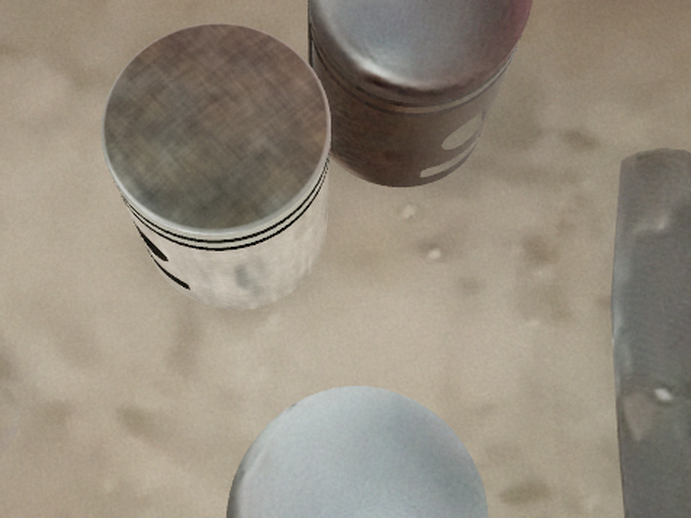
Checking: how far is the cylinder near (x=205, y=97) from my camera right now (metres)? -> approx. 0.248 m
Estimate the distance from the camera to point (x=305, y=157). Give it in metres. -> approx. 0.247 m
Distance of point (x=463, y=449) relative to point (x=343, y=472) (metres)? -> approx. 0.028 m
Camera distance of point (x=443, y=19) (metres)? -> approx. 0.264 m
Quick one: depth of point (x=463, y=449) (metres)? -> approx. 0.230 m
How far does the camera sit from point (x=325, y=76) (metres)? -> approx. 0.282 m
please estimate depth for point (x=343, y=472)
Give it in metres. -> approx. 0.225 m
